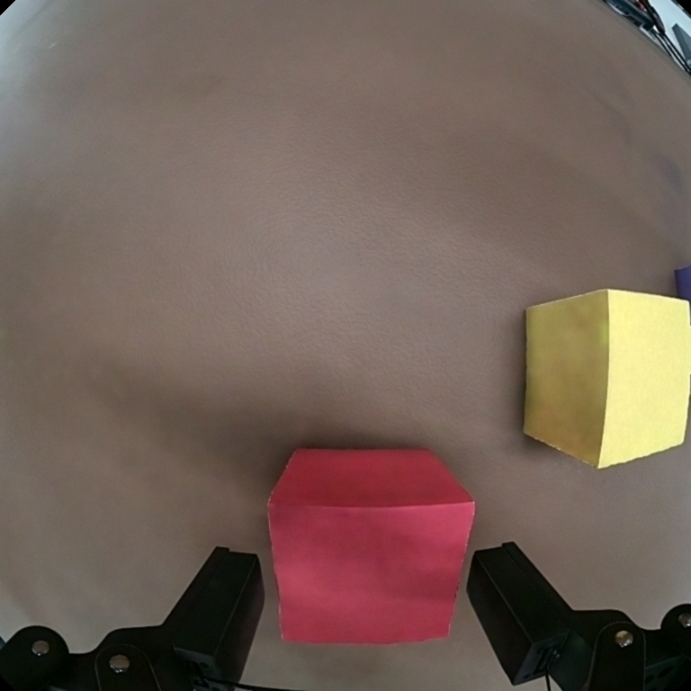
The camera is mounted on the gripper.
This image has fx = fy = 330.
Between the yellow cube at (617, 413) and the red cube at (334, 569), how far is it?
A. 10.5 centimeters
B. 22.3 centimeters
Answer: A. 10.5 centimeters
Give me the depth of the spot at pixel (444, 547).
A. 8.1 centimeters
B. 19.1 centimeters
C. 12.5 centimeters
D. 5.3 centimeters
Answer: A. 8.1 centimeters
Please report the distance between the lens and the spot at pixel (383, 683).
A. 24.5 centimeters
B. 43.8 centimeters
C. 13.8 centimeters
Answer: C. 13.8 centimeters
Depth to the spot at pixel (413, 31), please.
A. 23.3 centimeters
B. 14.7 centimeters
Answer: B. 14.7 centimeters
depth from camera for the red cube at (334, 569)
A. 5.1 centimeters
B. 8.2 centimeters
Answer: B. 8.2 centimeters
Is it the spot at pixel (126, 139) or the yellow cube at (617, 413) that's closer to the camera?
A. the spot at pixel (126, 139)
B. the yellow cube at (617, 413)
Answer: B. the yellow cube at (617, 413)
